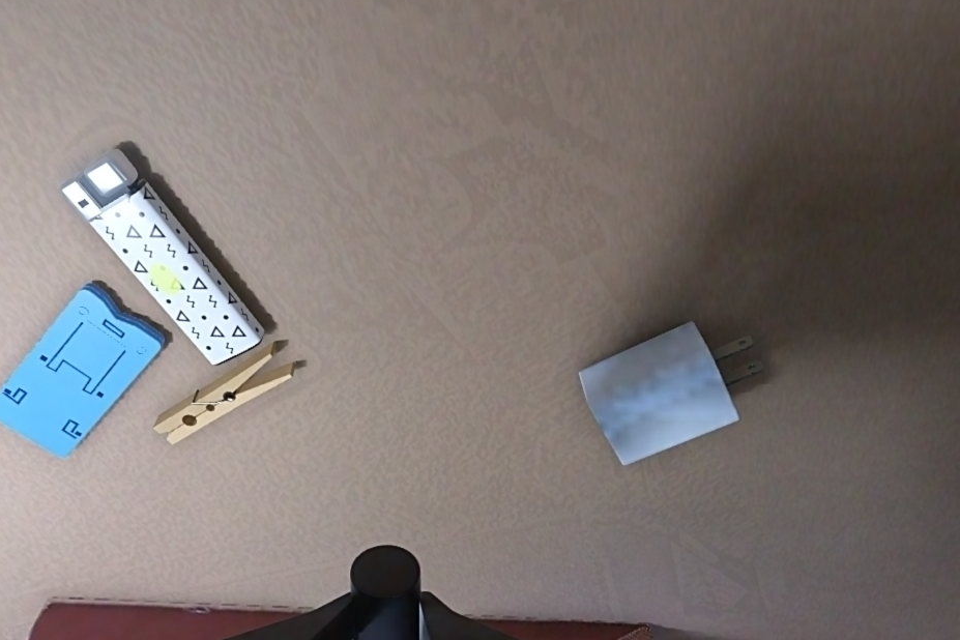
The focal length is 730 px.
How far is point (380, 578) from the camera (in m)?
0.18
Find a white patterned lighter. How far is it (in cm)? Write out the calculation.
Pixel: (141, 227)
Opposite edges: (86, 165), (242, 353)
Size in the image = sqrt((242 - 86)**2 + (353 - 165)**2) = 244 px
Physical size ~ 8.2 cm
Distance from the camera = focal length * physical size / size in the image = 730 * 8.2 / 244 = 24.5 cm
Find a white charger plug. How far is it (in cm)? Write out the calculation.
Pixel: (674, 387)
Opposite edges: (656, 336), (696, 436)
Size in the image = sqrt((696 - 656)**2 + (436 - 336)**2) = 108 px
Physical size ~ 4.1 cm
Distance from the camera = focal length * physical size / size in the image = 730 * 4.1 / 108 = 27.7 cm
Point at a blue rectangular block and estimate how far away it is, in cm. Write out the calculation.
Pixel: (82, 386)
Opposite edges: (36, 343), (112, 404)
Size in the image = sqrt((112 - 36)**2 + (404 - 343)**2) = 97 px
Physical size ~ 3.6 cm
Distance from the camera = focal length * physical size / size in the image = 730 * 3.6 / 97 = 27.1 cm
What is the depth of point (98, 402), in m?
0.29
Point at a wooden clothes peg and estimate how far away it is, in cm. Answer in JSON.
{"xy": [187, 412], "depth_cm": 29.1}
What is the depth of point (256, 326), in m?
0.27
